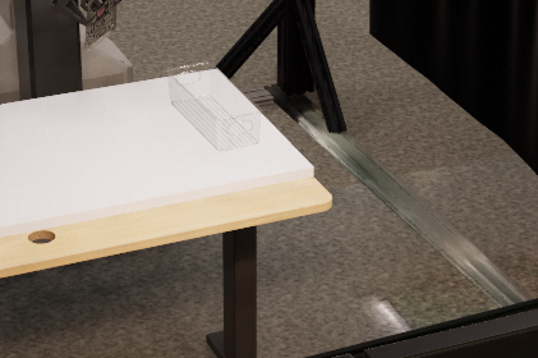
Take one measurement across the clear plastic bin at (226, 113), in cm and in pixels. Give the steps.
Real span ≈ 11.9 cm
Edges: (193, 125), (234, 84)
Apparent span = √((234 - 193)² + (125 - 84)²) = 58 px
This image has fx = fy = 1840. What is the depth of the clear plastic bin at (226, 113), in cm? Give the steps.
Distance from the camera = focal length · real span / apparent span = 1840 · 11.9 / 58 = 377.5 cm
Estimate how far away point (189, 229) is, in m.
3.365
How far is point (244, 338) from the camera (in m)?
3.869
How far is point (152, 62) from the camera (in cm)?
533.6
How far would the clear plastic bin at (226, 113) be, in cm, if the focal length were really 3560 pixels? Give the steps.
Distance from the camera = focal length · real span / apparent span = 3560 · 11.9 / 58 = 730.4 cm
